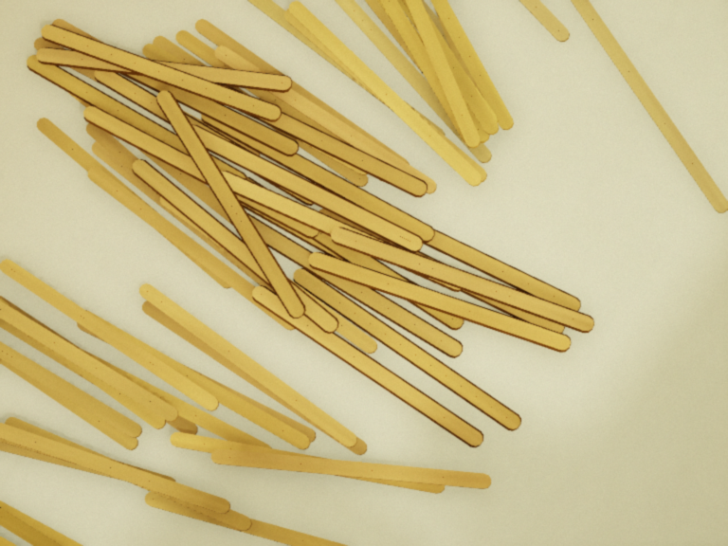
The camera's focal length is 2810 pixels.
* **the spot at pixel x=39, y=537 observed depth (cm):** 108
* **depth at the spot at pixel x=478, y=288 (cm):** 107
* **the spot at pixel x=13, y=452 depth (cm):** 109
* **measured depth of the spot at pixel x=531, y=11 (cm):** 109
